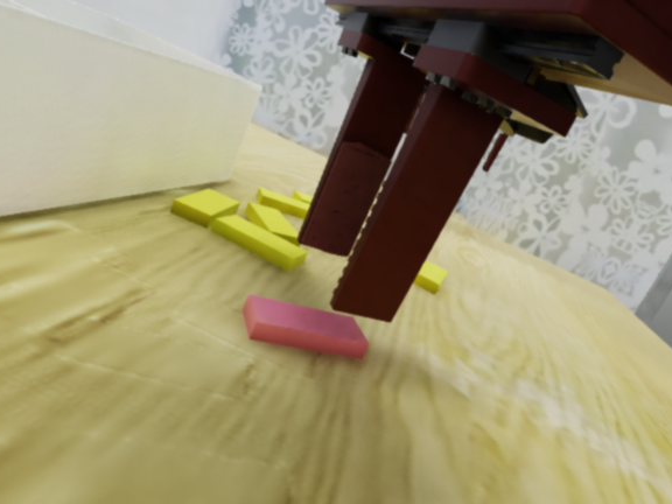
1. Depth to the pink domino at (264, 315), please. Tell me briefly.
Maybe 6.9 inches.
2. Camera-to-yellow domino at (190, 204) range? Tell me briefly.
Depth: 10.1 inches.
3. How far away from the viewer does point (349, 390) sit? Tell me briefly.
6.6 inches from the camera.
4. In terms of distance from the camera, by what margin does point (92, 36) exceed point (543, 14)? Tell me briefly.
by 3.8 inches
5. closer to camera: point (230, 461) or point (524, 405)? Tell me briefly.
Point (230, 461) is nearer.
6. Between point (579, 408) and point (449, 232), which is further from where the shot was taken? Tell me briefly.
I'd go with point (449, 232).
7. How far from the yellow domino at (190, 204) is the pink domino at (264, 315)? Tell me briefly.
approx 4.1 inches
